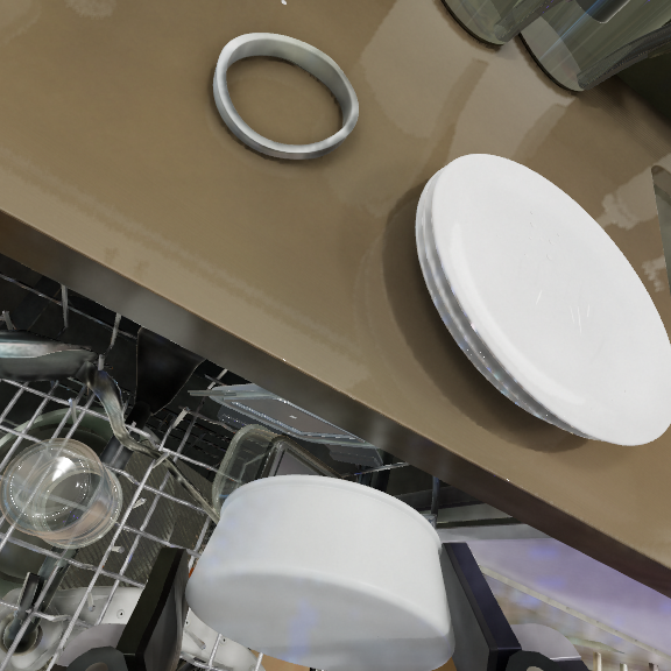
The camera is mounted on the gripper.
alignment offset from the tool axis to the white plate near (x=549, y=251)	Right: 164 millimeters / up: 88 millimeters
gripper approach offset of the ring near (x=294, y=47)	208 millimeters
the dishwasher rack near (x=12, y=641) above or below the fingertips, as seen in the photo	Below
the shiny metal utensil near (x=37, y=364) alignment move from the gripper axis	Left: 257 millimeters / down: 21 millimeters
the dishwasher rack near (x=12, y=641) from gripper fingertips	377 millimeters
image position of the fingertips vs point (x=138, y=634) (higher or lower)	Higher
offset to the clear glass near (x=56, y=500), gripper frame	Left: 163 millimeters / down: 69 millimeters / forward: 138 millimeters
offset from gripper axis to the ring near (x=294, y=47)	Left: 10 millimeters / up: 220 millimeters
